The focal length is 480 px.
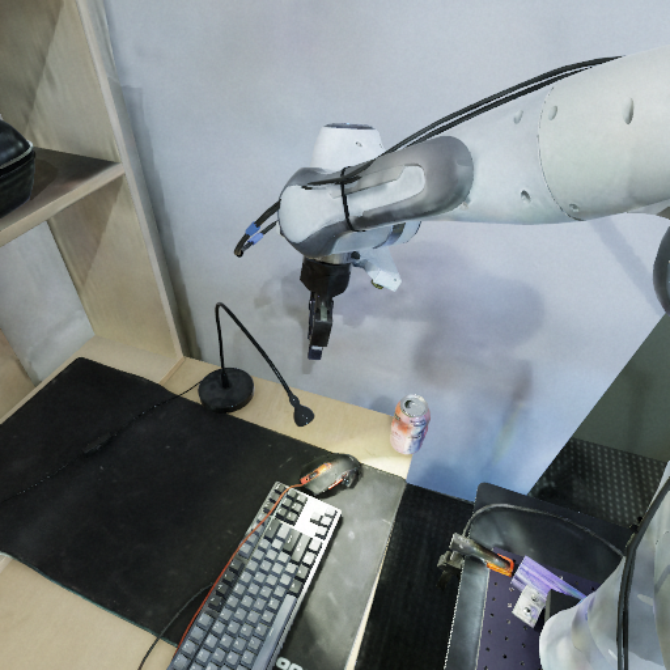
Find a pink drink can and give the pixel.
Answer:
[402,431]

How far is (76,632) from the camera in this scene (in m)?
0.72

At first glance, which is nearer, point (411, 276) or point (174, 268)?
point (411, 276)

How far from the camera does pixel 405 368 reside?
1426 mm

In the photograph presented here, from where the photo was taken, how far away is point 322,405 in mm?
1062

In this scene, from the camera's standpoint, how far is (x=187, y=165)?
121.7 cm

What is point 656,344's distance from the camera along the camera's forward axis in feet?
5.09

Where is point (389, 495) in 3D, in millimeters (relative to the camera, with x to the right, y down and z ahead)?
(102, 300, 900)

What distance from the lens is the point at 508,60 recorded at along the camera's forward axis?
2.846 feet

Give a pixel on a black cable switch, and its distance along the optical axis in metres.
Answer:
(98, 444), 0.925 metres

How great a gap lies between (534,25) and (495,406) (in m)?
0.95

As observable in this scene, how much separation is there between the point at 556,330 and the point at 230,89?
94.7 centimetres

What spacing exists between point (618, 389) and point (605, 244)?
0.90 meters

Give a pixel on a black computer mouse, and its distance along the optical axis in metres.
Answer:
(348, 470), 0.902 metres

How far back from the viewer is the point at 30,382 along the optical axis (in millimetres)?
1043

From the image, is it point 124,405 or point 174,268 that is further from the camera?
point 174,268

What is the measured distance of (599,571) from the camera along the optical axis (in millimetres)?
833

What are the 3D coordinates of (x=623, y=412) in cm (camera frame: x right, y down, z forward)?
(105.8, 28.6, 176.5)

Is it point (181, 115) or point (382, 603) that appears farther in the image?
point (382, 603)

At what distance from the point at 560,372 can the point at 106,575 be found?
1114mm

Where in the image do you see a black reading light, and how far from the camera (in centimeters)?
[237, 391], 105.3 centimeters
